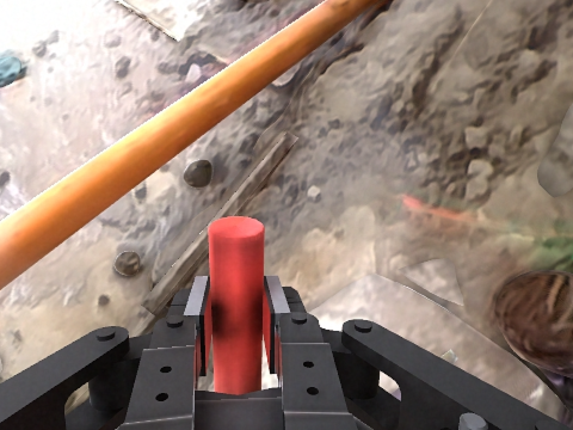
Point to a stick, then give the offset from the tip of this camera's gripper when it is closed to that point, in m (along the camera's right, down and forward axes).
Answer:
(166, 287), offset (-0.213, 0.103, 0.571)

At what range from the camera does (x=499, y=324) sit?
608 mm

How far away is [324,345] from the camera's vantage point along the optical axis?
0.308 feet

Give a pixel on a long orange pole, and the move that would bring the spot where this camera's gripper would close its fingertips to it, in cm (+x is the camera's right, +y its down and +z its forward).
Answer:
(86, 189), offset (-30.9, -7.8, 45.5)

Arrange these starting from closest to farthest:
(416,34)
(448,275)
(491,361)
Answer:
(491,361) < (448,275) < (416,34)

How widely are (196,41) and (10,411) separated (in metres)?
1.13

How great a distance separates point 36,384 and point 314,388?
0.204 feet

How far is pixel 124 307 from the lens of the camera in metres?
0.77

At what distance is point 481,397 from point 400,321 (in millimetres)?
561

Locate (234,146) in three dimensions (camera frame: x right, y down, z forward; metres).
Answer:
(-0.131, -0.171, 0.941)

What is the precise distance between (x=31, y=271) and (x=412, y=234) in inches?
30.41

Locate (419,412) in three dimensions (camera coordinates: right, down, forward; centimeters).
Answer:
(3.1, 4.7, 9.2)

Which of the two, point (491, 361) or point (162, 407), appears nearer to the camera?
point (162, 407)

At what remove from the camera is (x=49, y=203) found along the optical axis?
0.58 meters

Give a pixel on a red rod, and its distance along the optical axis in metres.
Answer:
(246, 311), 0.140 metres

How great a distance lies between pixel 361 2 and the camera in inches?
40.21

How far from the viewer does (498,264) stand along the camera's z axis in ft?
2.12

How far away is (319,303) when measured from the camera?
0.66 meters

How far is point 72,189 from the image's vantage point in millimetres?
598

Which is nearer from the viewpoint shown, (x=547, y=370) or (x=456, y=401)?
(x=456, y=401)
